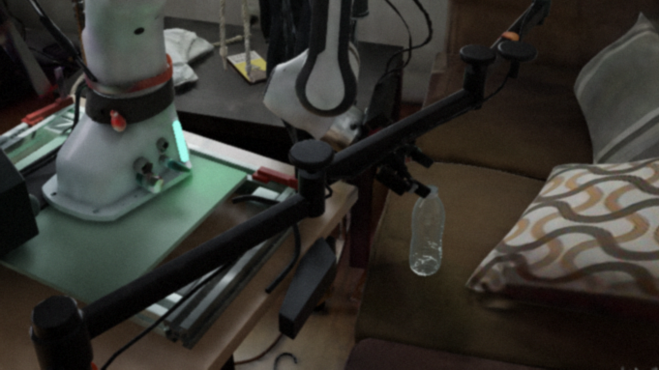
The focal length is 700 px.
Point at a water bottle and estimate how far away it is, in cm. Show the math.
Pixel: (424, 217)
Edges: (412, 234), (442, 236)
Apparent size = √((442 - 412)² + (236 - 234)²) = 30 px
True size ≈ 5.7 cm
Depth = focal length · true size / apparent size = 700 · 5.7 / 30 = 133.0 cm
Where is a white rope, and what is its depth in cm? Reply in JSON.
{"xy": [223, 30], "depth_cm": 164.0}
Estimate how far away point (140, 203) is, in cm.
100.3
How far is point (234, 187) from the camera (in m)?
1.055
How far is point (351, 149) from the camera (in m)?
0.717
